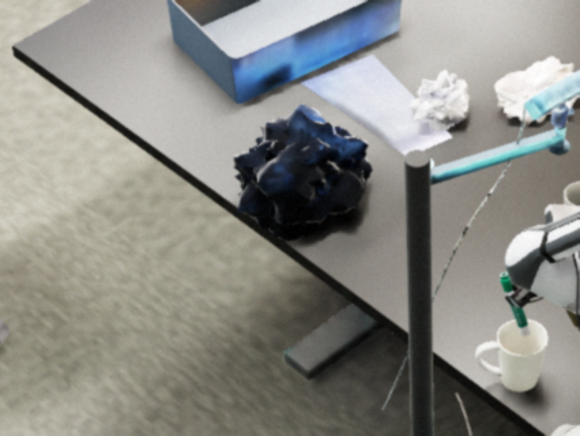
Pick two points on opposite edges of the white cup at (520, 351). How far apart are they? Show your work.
Real size ≈ 12.0 cm
Edge pixels: (497, 375), (544, 328)
Apparent size = sqrt((544 - 497)^2 + (375 - 328)^2) = 66 px
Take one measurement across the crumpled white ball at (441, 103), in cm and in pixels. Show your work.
Real size ≈ 11.2 cm
Edge pixels: (429, 125), (457, 76)
Apparent size = sqrt((457 - 429)^2 + (125 - 76)^2) = 56 px
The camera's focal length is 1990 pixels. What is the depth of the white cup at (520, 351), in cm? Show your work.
Depth = focal length * real size / apparent size = 1990 * 12.0 / 66 = 361.8 cm
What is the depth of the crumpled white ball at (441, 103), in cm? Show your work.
Depth = focal length * real size / apparent size = 1990 * 11.2 / 56 = 398.0 cm
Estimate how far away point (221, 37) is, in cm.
422.5
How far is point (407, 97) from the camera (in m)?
4.063
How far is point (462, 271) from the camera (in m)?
3.702
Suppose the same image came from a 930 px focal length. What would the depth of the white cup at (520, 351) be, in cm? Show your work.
Depth = focal length * real size / apparent size = 930 * 12.0 / 66 = 169.1 cm
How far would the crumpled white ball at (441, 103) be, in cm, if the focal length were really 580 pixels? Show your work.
Depth = focal length * real size / apparent size = 580 * 11.2 / 56 = 116.0 cm
